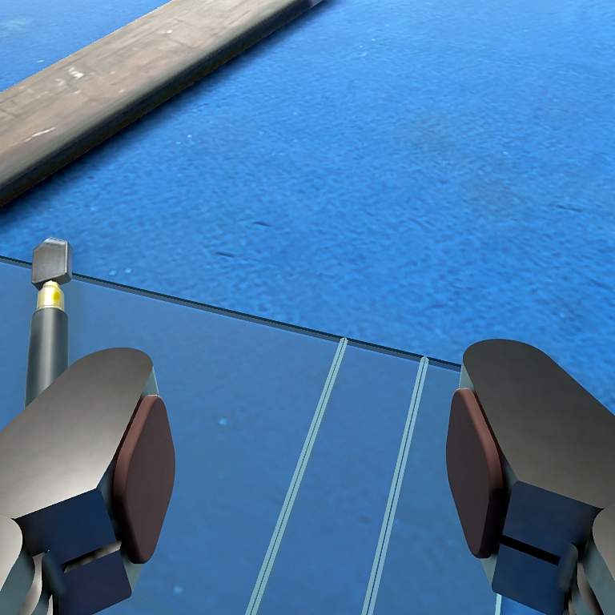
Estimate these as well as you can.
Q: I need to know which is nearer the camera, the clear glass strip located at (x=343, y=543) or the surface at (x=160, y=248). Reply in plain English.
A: The clear glass strip located at (x=343, y=543), by the look of it.
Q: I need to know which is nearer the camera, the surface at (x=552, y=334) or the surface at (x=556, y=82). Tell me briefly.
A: The surface at (x=552, y=334), by the look of it.
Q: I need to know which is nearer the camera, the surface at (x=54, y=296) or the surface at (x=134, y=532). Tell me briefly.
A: The surface at (x=134, y=532), by the look of it.
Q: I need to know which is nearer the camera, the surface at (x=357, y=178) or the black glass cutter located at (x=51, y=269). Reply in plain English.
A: The black glass cutter located at (x=51, y=269), by the look of it.
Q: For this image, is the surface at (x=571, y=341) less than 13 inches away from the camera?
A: yes
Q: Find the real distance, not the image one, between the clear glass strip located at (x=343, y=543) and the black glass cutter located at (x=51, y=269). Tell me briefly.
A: About 6 inches, straight-line.
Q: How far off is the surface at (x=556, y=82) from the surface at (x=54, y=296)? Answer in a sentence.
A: The distance is about 12 inches.
